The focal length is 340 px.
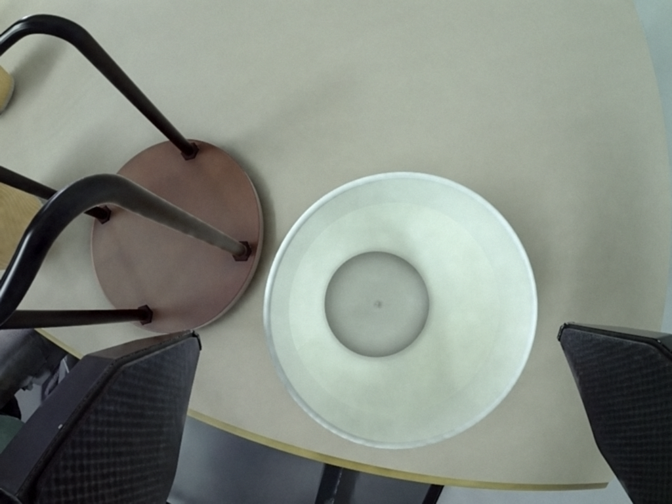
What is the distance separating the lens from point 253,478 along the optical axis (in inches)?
34.17

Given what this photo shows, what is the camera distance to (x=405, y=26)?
0.614 feet

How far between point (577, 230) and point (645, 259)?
0.069 meters

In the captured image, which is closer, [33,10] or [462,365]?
[462,365]

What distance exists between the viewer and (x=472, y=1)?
191 mm

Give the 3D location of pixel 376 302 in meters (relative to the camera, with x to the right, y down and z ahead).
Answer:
(0.019, 0.023, 0.159)

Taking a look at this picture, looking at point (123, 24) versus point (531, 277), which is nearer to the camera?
point (531, 277)

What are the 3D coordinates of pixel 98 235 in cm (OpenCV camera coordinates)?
(-13.5, -1.0, 16.3)

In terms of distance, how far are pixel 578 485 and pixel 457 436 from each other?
111 millimetres

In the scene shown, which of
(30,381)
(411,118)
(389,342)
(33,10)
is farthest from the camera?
(30,381)

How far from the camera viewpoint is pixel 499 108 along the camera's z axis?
179 mm

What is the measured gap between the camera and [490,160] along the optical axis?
0.174 metres

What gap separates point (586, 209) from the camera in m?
0.170

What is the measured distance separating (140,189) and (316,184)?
0.113 meters

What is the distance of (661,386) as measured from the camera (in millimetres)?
36

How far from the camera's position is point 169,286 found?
15.9 centimetres

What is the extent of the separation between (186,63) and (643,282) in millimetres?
336
